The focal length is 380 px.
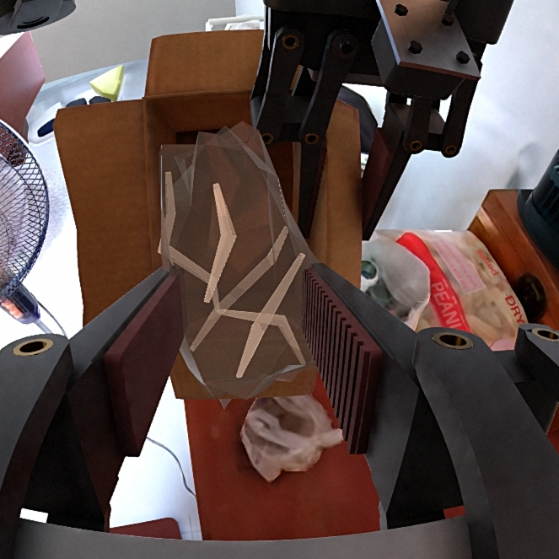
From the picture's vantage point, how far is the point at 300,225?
0.703 ft

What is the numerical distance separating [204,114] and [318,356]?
16.9 centimetres

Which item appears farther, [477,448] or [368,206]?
[368,206]

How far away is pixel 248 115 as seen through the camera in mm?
217

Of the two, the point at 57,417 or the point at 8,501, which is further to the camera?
the point at 57,417

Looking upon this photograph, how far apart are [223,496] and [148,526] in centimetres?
94.8

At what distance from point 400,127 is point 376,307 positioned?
0.119 metres

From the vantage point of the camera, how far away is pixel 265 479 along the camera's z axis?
28.2 cm

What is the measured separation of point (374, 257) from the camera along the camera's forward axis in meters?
0.347

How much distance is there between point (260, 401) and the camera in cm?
30.6

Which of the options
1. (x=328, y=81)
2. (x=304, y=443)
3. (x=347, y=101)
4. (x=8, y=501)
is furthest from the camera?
(x=347, y=101)

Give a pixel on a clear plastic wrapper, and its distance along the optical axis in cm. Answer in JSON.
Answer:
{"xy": [260, 241], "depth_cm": 10.9}

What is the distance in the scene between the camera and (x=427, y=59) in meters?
0.089

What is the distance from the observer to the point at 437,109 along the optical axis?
0.175 meters

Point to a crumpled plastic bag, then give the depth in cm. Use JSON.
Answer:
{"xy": [299, 440], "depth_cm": 26.6}

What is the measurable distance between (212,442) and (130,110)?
270 millimetres

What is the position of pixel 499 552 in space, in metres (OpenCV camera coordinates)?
(0.014, 0.016, 0.016)

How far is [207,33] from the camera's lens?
0.576ft

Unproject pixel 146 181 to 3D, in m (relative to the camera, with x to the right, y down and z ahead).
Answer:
(-0.063, -0.048, 0.170)
